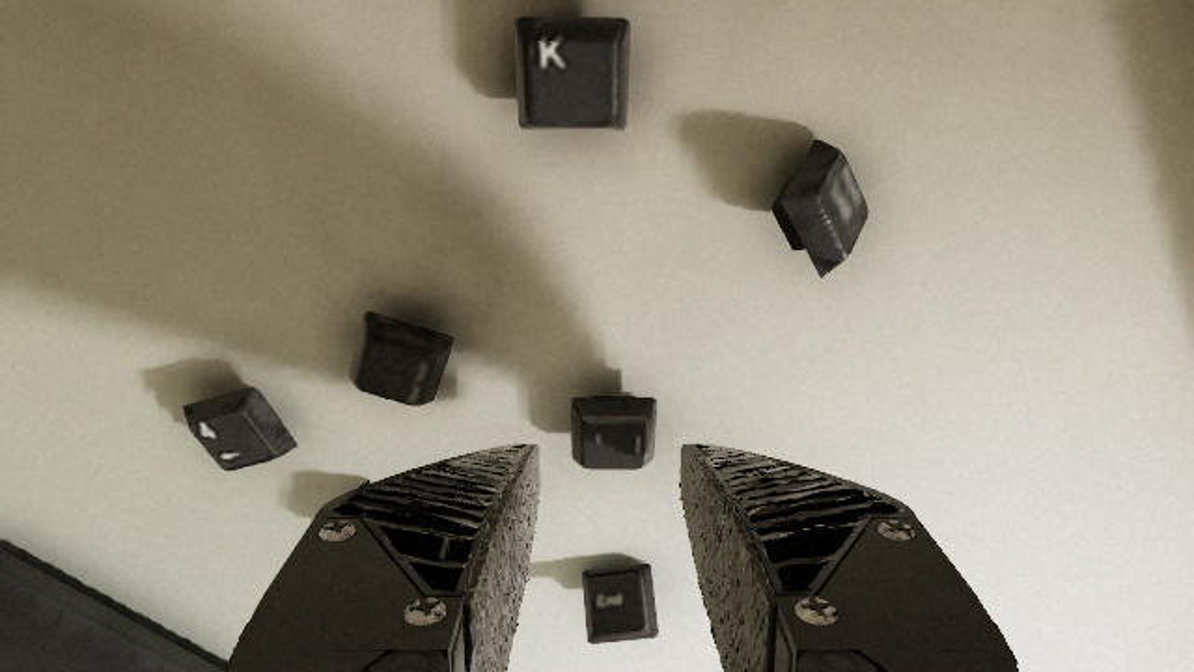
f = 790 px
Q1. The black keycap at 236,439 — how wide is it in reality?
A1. 1.6 centimeters

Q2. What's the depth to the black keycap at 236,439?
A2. 16.3 centimeters

